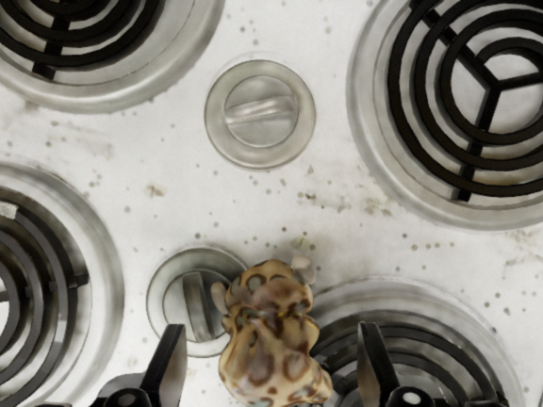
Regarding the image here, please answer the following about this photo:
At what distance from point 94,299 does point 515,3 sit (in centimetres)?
23.8

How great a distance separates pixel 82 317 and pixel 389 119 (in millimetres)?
172

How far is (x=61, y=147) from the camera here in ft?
0.741

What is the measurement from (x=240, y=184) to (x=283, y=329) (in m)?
0.075

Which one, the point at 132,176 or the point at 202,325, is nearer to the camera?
the point at 202,325

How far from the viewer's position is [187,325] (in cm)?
21.3

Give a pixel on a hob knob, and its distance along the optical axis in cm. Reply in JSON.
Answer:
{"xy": [246, 111], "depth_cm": 20.3}

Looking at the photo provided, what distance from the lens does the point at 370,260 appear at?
0.729 ft

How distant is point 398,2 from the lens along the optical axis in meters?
0.210

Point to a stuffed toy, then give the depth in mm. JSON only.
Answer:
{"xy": [276, 295], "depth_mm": 184}

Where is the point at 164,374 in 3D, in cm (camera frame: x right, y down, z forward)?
(-3.2, 5.1, 13.7)

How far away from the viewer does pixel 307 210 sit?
22.3cm

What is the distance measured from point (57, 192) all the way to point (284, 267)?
0.113 meters

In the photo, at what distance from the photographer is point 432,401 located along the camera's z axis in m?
0.121

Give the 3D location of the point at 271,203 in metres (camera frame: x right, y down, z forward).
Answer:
(0.000, 0.000, 0.223)

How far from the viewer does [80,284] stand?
208 mm

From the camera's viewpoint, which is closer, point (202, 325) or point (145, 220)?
point (202, 325)

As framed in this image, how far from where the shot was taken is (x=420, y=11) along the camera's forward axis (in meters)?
0.204
